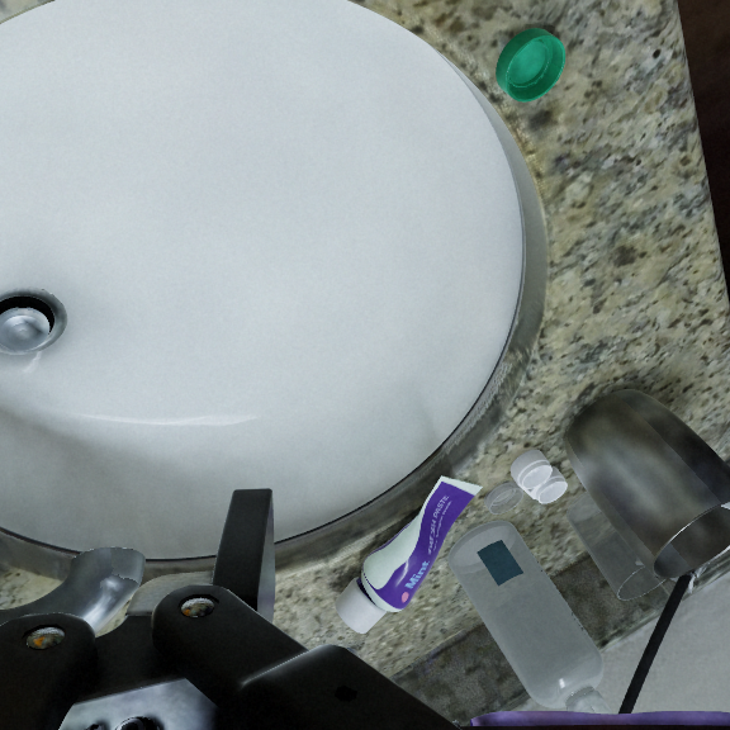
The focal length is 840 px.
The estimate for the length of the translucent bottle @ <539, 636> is 13.6 centimeters.
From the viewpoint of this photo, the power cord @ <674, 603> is 62.2 centimeters away.
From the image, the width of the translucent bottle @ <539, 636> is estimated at 5.8 centimeters.
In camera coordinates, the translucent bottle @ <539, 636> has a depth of 58.1 centimeters.
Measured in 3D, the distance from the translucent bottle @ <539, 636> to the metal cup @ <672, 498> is 13.9 centimeters.
